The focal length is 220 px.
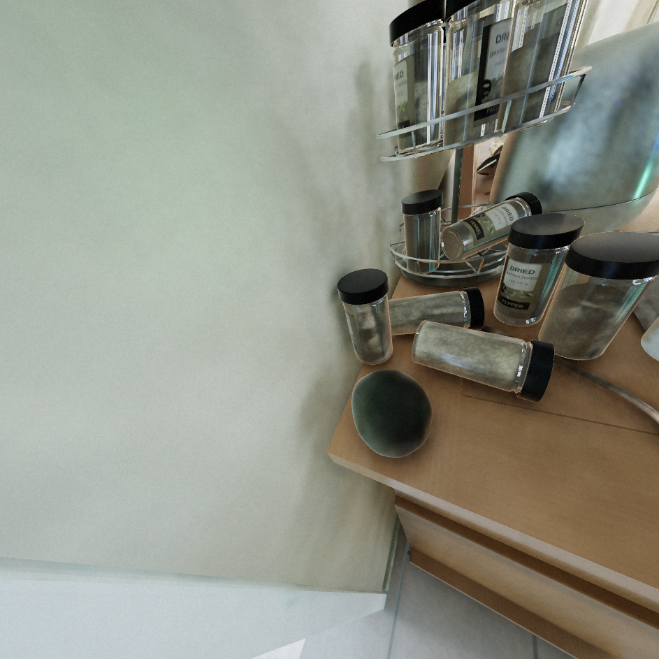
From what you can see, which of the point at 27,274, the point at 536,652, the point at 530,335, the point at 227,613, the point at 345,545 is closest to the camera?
the point at 27,274

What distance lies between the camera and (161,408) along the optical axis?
3.43 inches

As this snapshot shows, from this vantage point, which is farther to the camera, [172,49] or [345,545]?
[345,545]

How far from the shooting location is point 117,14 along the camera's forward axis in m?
0.063

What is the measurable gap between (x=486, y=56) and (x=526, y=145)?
17.9 cm

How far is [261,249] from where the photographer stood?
11.9 centimetres

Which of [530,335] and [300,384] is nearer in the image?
[300,384]

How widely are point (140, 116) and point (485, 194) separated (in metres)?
0.634

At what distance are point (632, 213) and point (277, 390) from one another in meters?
0.434

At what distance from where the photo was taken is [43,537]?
0.065 metres

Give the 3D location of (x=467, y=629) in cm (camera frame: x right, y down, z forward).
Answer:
(36.1, 78.7, 60.7)

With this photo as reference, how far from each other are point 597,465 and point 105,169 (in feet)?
0.880

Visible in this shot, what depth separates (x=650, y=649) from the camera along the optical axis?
0.306m

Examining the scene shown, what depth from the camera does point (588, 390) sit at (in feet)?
0.540

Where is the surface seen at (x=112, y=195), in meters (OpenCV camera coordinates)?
(-0.066, -0.041, 0.067)

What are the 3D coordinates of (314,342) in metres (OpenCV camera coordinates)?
(-0.012, 0.010, 0.177)

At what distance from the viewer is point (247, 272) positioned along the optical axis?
11.3 cm

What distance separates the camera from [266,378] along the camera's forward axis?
0.135 meters

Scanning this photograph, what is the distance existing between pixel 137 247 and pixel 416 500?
0.436 meters

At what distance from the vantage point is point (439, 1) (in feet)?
0.516

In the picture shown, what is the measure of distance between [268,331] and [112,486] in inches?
3.30

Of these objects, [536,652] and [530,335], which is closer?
[530,335]

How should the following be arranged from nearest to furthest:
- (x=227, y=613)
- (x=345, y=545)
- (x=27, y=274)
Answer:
(x=27, y=274)
(x=227, y=613)
(x=345, y=545)
